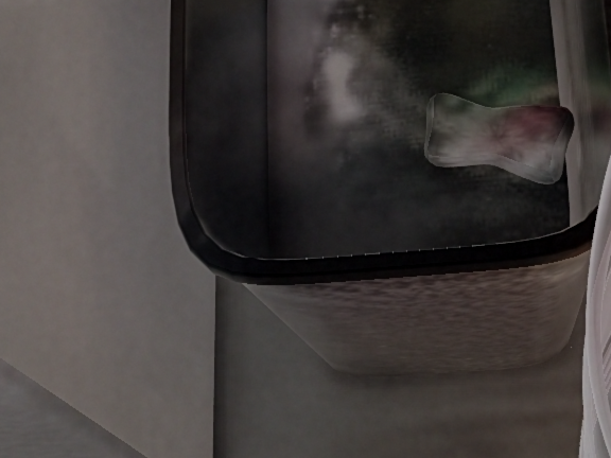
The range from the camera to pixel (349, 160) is 0.630 m.
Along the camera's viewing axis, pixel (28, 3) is 0.464 m out.
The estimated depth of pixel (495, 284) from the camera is 0.513 m.
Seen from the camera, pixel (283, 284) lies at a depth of 0.489 m.
